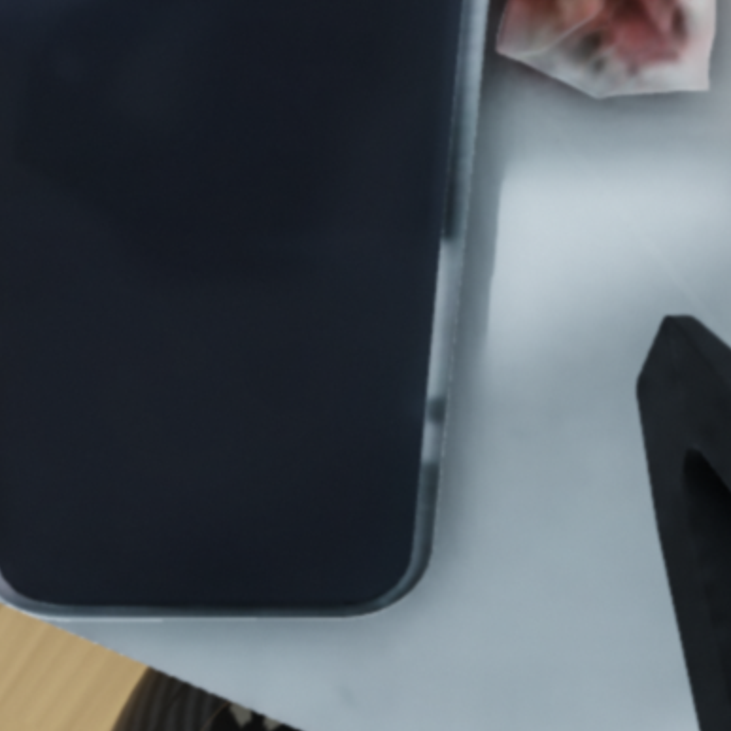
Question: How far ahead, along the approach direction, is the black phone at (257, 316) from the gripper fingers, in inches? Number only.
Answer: 1

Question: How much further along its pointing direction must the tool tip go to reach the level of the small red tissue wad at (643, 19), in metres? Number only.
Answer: 0.04

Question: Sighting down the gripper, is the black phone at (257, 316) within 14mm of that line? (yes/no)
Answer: no

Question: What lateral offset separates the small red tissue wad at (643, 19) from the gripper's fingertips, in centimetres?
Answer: right 6

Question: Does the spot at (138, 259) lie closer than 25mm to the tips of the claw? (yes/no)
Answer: no

